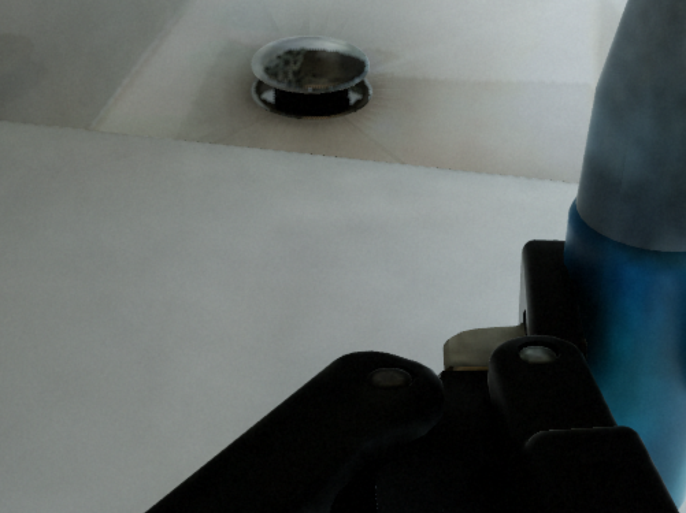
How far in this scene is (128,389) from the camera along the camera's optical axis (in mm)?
237

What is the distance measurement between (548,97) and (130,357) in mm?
415

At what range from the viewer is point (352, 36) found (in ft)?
2.219

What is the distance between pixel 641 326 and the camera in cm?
14.5

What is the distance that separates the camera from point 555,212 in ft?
0.960

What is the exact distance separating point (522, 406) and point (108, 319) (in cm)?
16.1

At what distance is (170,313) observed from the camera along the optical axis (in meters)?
0.258

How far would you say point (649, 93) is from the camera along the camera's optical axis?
131 mm

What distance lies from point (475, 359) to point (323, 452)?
0.117 feet

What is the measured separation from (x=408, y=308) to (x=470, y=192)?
2.23 inches

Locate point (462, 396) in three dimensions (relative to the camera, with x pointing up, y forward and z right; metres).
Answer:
(-0.017, 0.128, 0.015)

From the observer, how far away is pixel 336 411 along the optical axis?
0.374ft

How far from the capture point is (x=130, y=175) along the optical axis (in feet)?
1.007

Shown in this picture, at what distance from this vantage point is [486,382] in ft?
0.423

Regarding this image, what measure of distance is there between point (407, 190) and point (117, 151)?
0.085 meters

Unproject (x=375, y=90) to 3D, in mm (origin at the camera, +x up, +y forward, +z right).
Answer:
(96, 621, 20)

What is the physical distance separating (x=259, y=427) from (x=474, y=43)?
58.5cm

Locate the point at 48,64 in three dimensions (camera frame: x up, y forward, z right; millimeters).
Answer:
(90, 526, -137)
